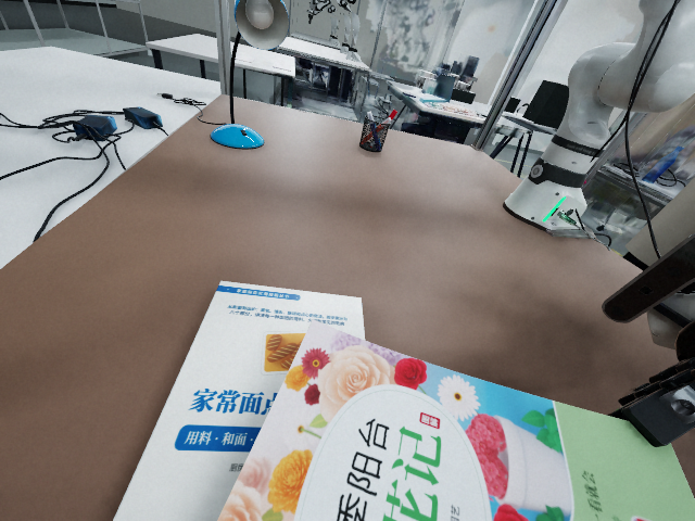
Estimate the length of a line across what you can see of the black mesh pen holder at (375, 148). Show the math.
True span ≈ 13.1 cm
Opposite edges: (367, 150), (378, 116)
Span in the image = sqrt((378 - 367)^2 + (150 - 116)^2) = 36 px
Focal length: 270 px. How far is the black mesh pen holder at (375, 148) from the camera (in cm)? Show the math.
Distance = focal length * true span / span in the image = 270 * 13.1 / 36 = 98.2 cm
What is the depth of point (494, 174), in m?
1.047
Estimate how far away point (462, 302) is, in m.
0.444
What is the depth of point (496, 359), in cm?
37.0
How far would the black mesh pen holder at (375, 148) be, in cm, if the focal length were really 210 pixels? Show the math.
Distance = focal length * true span / span in the image = 210 * 13.1 / 36 = 76.4 cm
